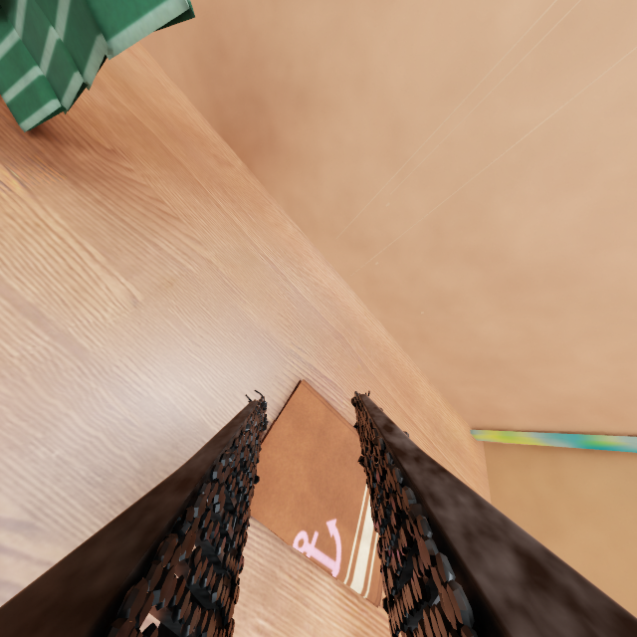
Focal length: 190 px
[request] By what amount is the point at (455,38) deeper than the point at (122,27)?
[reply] About 10.6 centimeters further away.
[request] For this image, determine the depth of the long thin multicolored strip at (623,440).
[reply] 39.4 centimeters.
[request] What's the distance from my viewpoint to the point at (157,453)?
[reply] The point at (157,453) sits about 19.2 centimeters away.
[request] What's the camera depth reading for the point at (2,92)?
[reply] It's roughly 21.6 centimeters from the lens.
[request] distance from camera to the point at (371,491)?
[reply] I'd estimate 6.2 centimeters.
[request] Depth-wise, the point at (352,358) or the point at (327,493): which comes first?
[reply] The point at (327,493) sits closer.
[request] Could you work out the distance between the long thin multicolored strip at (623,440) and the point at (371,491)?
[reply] That's roughly 73.0 centimeters.
